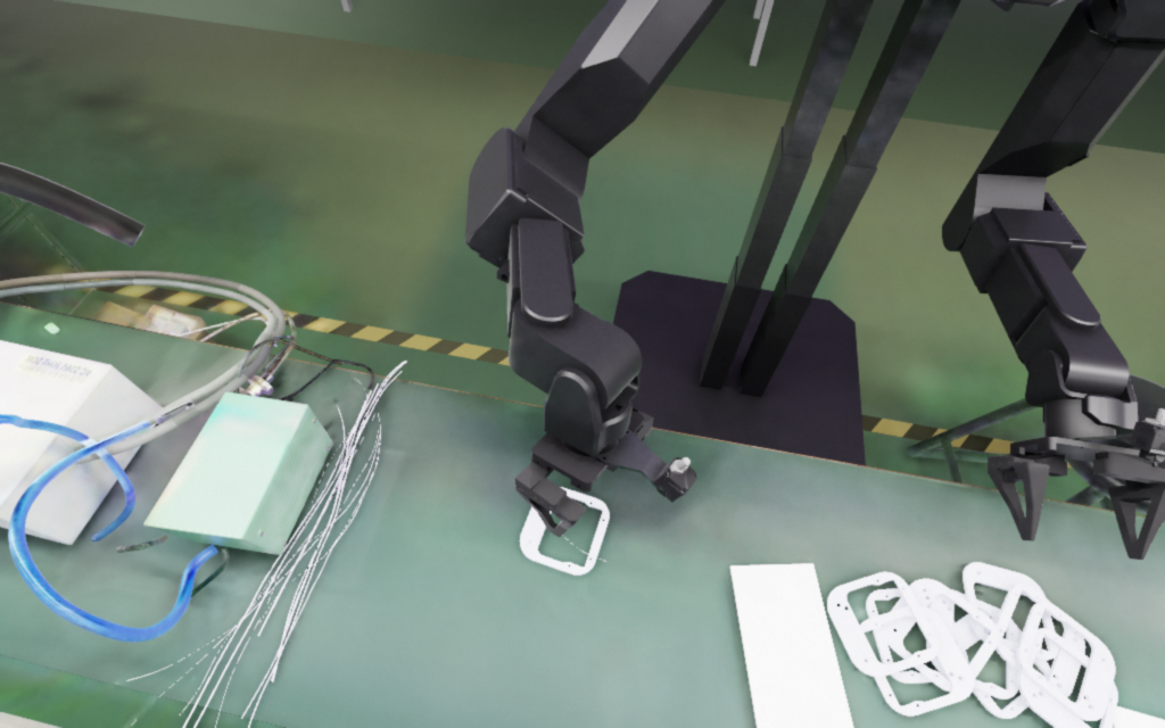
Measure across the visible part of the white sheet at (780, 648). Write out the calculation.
Physical size ≈ 9.2 cm
Endpoints: (744, 654), (831, 640)
Apparent size = √((831 - 744)² + (654 - 640)²) = 88 px
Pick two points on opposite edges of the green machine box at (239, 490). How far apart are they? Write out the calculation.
Physical size ≈ 12.6 cm
Endpoints: (184, 457), (294, 524)
Apparent size = √((294 - 184)² + (524 - 457)²) = 129 px
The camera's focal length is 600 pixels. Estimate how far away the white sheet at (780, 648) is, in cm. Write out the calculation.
Distance from the camera = focal length × physical size / apparent size = 600 × 9.2 / 88 = 62.7 cm
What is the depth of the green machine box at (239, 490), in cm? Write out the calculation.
Distance from the camera = focal length × physical size / apparent size = 600 × 12.6 / 129 = 58.6 cm
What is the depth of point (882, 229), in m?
2.092
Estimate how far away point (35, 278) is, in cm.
86.8
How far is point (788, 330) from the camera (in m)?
1.200
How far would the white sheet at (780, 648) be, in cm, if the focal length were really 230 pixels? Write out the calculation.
Distance from the camera = focal length × physical size / apparent size = 230 × 9.2 / 88 = 24.0 cm
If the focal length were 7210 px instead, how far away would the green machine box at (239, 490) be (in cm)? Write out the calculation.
Distance from the camera = focal length × physical size / apparent size = 7210 × 12.6 / 129 = 704.2 cm
